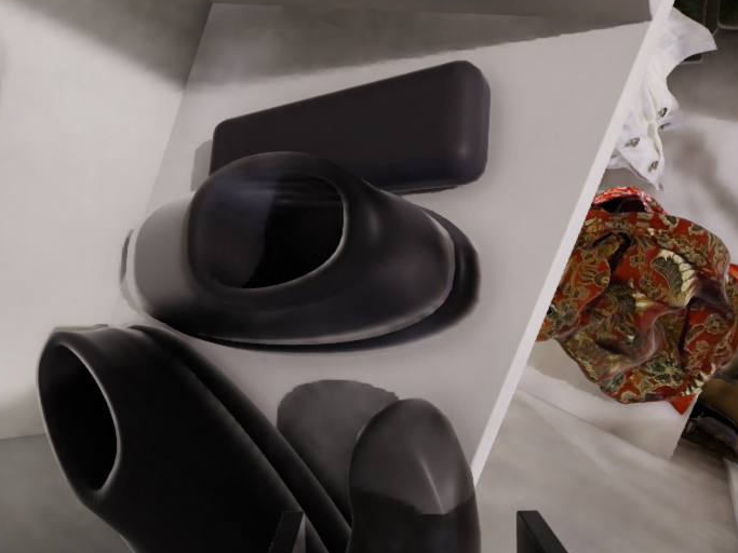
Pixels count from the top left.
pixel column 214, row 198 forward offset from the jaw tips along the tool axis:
32 mm
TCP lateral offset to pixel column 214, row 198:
Left: 83 mm
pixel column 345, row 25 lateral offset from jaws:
Left: 29 mm
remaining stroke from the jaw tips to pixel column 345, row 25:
101 mm
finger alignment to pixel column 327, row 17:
Left: 40 mm / up: 249 mm
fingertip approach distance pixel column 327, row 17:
109 mm
